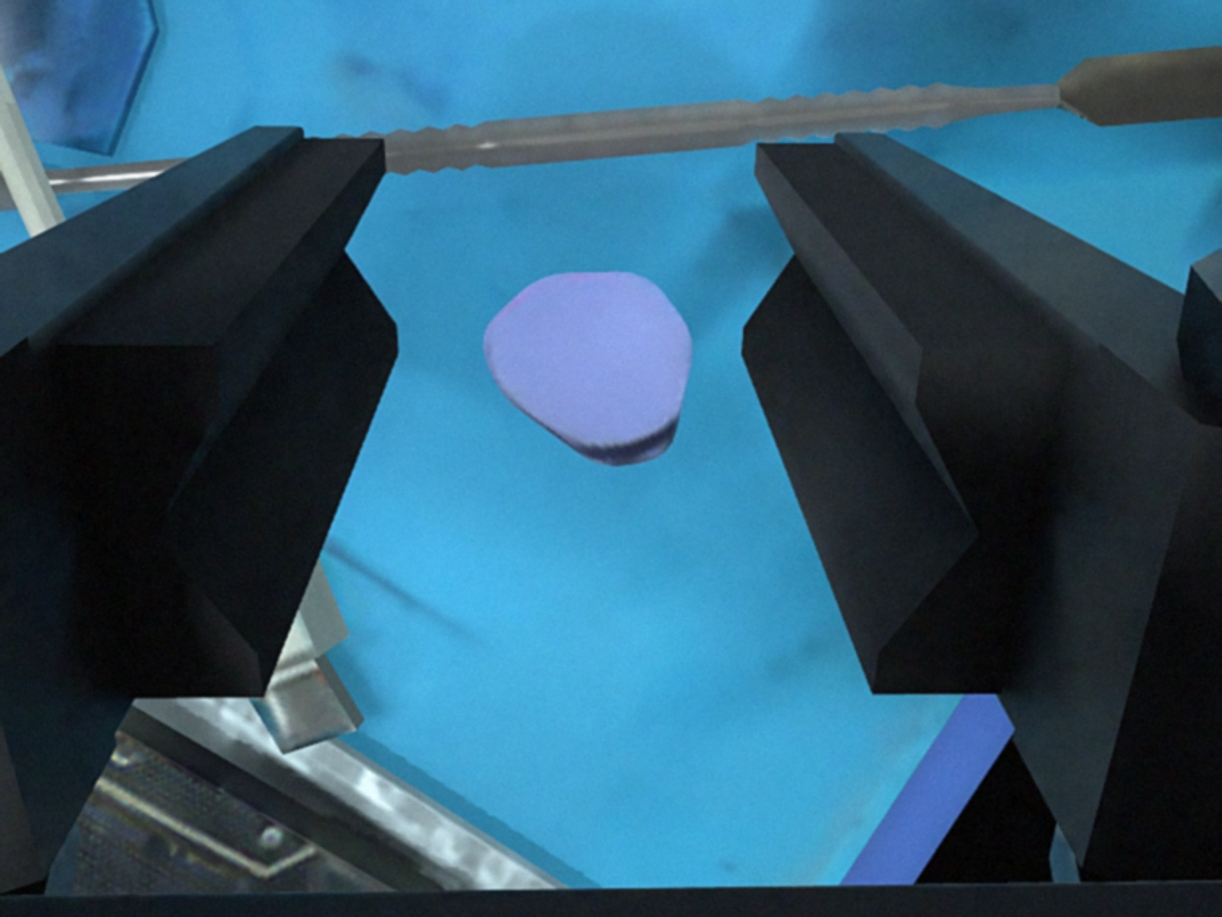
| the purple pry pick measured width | 2.1 cm |
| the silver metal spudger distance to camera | 12.1 cm |
